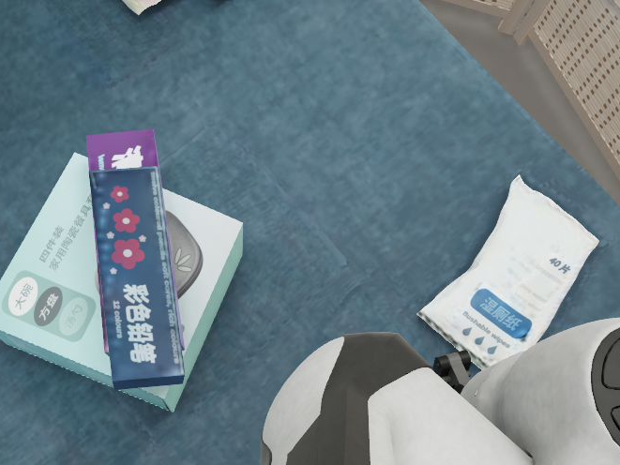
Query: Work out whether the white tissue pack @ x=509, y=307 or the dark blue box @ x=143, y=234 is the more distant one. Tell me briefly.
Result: The white tissue pack is farther.
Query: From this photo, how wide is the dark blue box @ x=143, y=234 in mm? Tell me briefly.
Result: About 52mm.
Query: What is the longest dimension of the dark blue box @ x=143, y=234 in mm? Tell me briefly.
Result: About 168mm.
